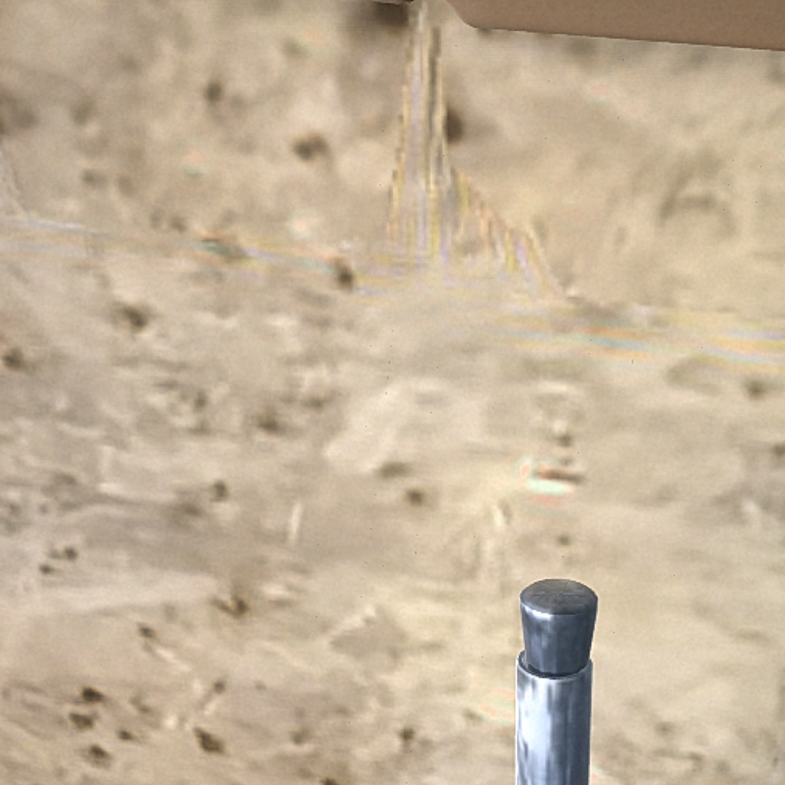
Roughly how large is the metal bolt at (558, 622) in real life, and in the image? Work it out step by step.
Physical size ≈ 1.2 cm
Edges: (558, 579), (558, 676)
Size in the image = 676 − 579 = 97 px
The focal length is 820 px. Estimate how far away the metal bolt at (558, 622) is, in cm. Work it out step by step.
Distance from the camera = focal length × physical size ÷ size in the image = 820 × 1.2 ÷ 97 = 10.1 cm
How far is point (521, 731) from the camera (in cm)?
10.4
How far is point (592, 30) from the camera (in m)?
0.178
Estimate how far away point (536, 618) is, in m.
0.098
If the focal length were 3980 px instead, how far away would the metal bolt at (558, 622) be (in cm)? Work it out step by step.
Distance from the camera = focal length × physical size ÷ size in the image = 3980 × 1.2 ÷ 97 = 49.2 cm
